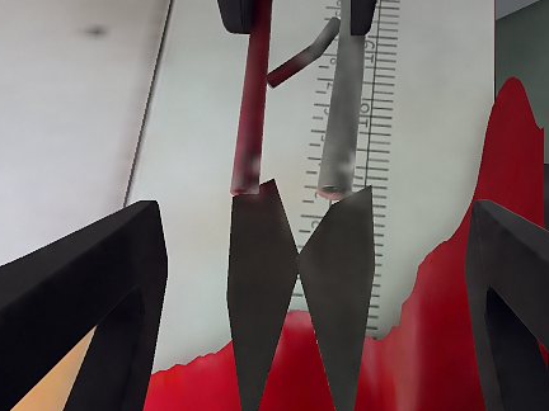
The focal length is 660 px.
nearer of the thread snips at 350,250 and the spot at pixel 458,396: thread snips at 350,250
measured distance the thread snips at 350,250 to the spot at pixel 458,396 (centimetres): 9.2
camera depth of the spot at pixel 467,12 (centimetres): 22.9
